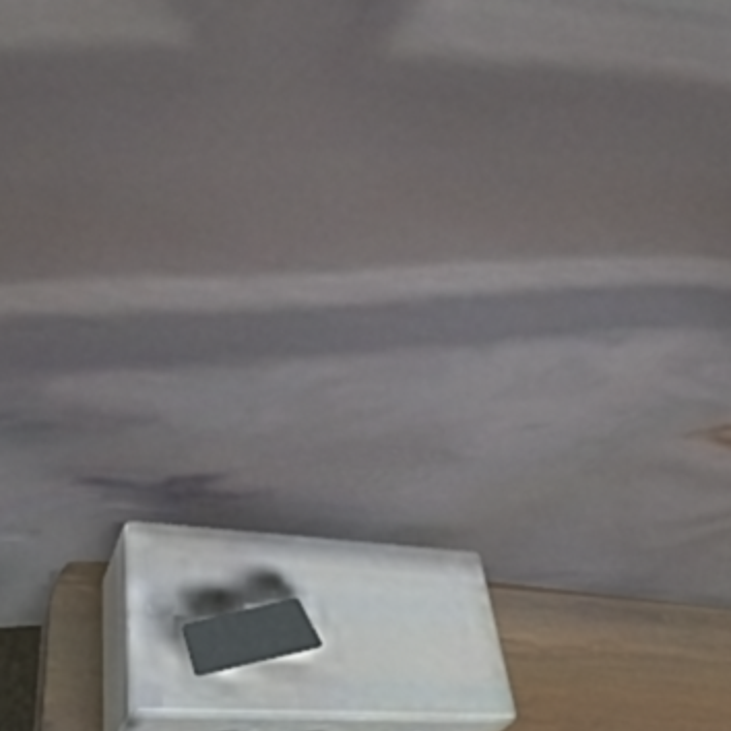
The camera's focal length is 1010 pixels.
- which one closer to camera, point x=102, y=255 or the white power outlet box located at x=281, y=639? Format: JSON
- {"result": "point x=102, y=255"}
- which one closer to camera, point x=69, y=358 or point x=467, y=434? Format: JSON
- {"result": "point x=69, y=358"}
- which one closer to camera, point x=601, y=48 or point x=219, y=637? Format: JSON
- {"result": "point x=601, y=48"}
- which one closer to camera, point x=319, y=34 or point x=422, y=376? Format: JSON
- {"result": "point x=319, y=34"}
